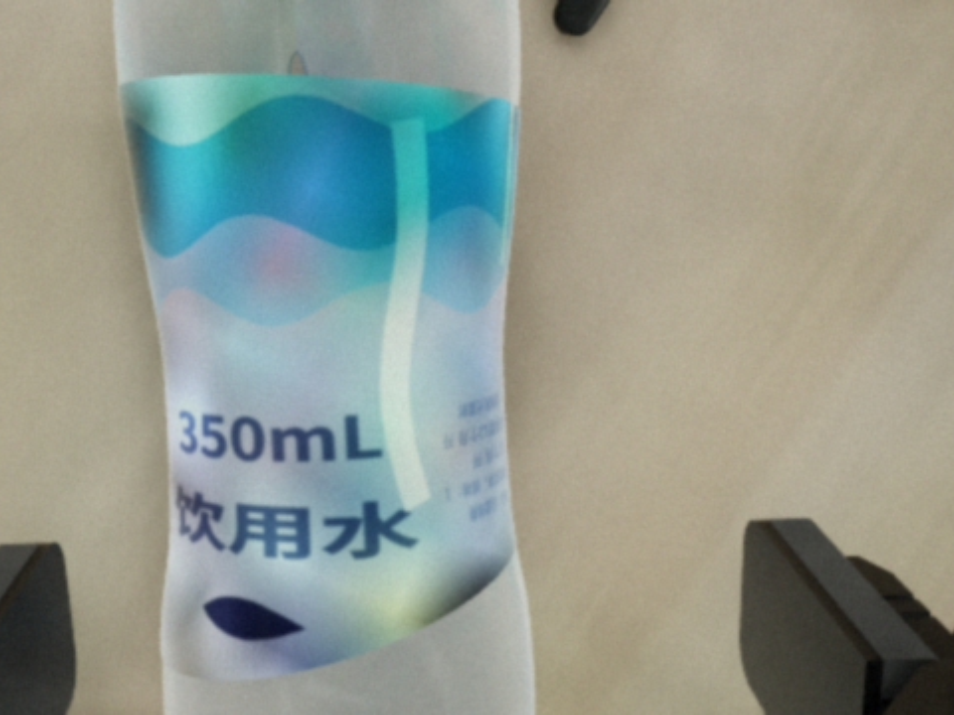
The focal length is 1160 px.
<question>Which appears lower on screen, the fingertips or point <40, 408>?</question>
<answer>the fingertips</answer>
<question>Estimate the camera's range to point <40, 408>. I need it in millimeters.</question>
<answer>192 mm</answer>
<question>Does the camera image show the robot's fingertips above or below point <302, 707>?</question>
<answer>above</answer>
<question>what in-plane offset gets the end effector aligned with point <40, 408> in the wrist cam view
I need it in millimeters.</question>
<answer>left 59 mm / up 10 mm</answer>
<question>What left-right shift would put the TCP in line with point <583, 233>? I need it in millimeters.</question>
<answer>right 32 mm</answer>
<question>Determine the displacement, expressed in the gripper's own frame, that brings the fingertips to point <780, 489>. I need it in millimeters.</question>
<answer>right 71 mm / down 11 mm / forward 63 mm</answer>
